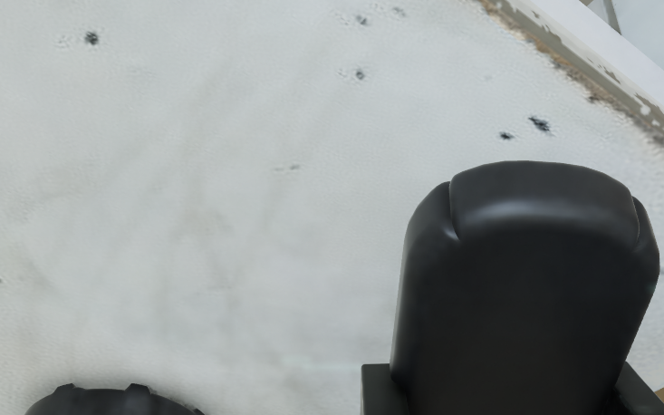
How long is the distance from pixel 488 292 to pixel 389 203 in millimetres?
90

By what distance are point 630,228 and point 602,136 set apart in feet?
0.273

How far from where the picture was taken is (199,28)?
0.620 ft

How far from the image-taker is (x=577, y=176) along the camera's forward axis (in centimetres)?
12.8

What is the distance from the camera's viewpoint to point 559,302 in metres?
0.135

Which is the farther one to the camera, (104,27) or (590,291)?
(104,27)

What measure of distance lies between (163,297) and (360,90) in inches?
3.59

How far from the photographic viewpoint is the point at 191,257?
0.788 feet

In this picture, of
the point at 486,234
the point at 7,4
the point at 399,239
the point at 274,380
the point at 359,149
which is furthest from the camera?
the point at 274,380

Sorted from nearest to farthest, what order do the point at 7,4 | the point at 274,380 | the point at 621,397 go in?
the point at 621,397 < the point at 7,4 < the point at 274,380

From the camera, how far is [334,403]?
28.8 cm

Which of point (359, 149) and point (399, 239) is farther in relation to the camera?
point (399, 239)

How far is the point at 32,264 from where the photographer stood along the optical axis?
0.245m

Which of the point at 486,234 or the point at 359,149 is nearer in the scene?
the point at 486,234

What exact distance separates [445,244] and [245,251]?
116 millimetres

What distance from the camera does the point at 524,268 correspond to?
130mm

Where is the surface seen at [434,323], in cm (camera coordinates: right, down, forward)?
(1.6, 1.8, 14.0)

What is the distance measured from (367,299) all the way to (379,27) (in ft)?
0.290

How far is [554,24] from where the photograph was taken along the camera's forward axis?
192 mm

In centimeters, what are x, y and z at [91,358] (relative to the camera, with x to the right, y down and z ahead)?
(-7.2, 4.5, 27.6)

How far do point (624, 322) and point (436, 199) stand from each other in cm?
3.5

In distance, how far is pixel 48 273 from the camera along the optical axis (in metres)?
0.248

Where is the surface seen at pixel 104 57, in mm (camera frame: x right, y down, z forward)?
(-48, -32, 195)
